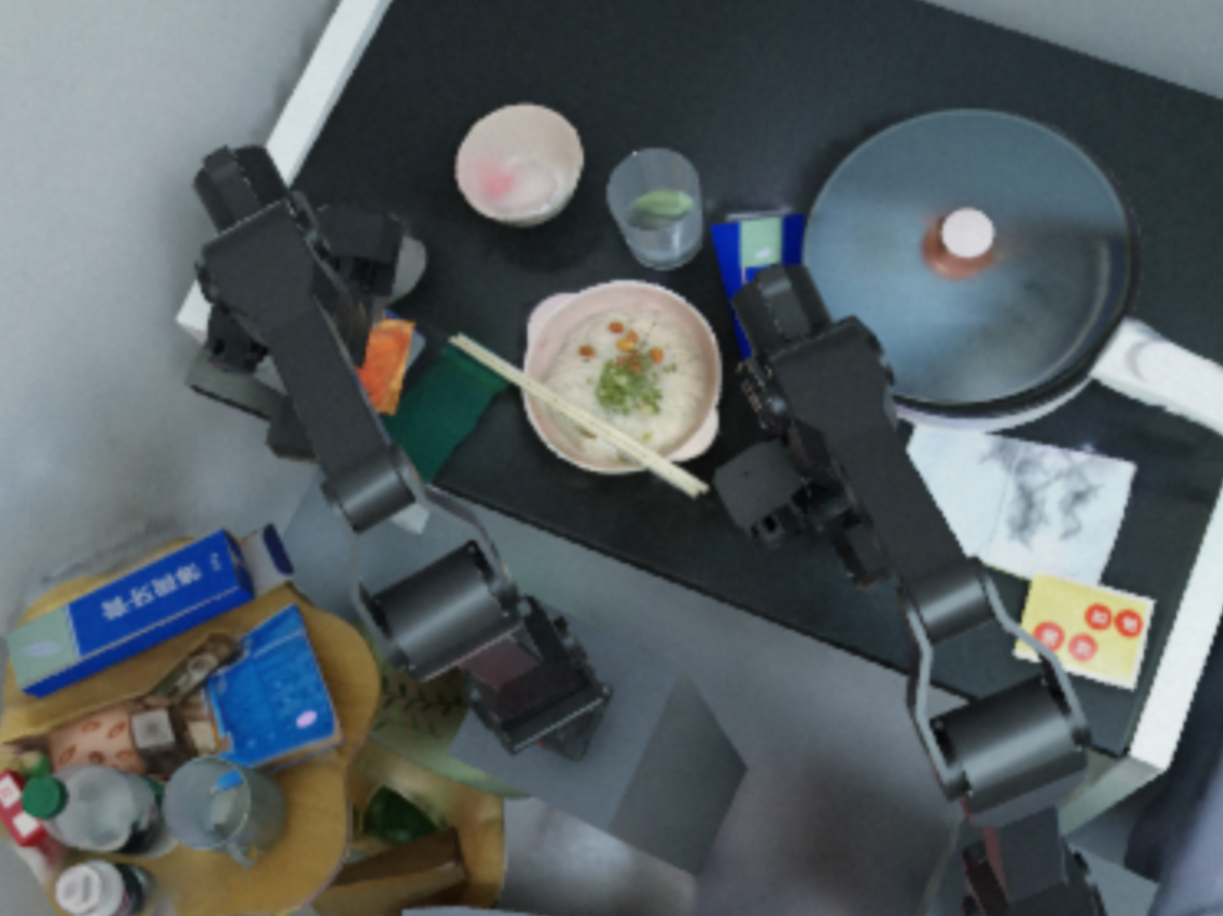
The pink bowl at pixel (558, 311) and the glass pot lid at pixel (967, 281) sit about 1.1 feet from each other.
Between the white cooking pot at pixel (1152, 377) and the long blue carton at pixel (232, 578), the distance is 2.6 feet.
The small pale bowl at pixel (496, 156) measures 0.3 feet across.
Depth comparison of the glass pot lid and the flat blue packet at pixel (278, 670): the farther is the flat blue packet.
